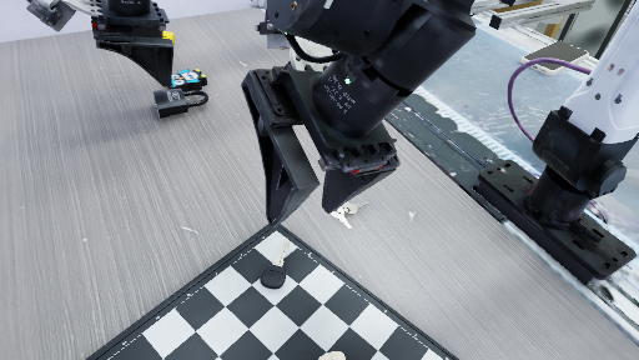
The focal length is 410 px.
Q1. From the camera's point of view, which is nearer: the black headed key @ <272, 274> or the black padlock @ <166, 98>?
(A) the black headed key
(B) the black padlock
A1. (A)

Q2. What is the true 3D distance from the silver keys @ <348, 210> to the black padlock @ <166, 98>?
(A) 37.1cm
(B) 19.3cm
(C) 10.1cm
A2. (A)

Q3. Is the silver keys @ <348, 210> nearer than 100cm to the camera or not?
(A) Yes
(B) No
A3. (A)

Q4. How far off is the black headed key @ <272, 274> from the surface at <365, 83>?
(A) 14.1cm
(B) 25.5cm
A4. (B)

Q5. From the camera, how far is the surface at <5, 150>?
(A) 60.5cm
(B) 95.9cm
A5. (A)

